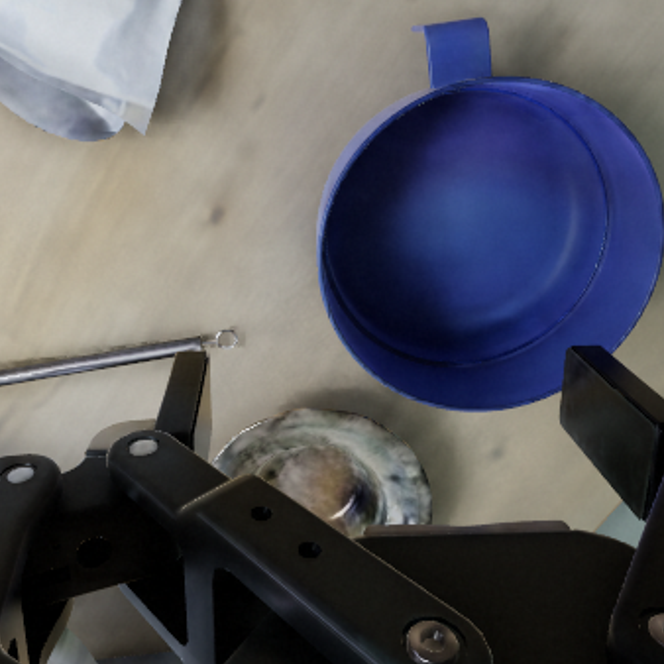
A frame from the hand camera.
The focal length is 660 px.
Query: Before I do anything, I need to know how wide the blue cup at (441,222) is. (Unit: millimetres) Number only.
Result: 111
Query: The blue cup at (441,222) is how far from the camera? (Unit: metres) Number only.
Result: 0.243
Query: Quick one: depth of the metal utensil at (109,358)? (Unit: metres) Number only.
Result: 0.251
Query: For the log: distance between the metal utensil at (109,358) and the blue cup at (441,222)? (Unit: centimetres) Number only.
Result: 13.5
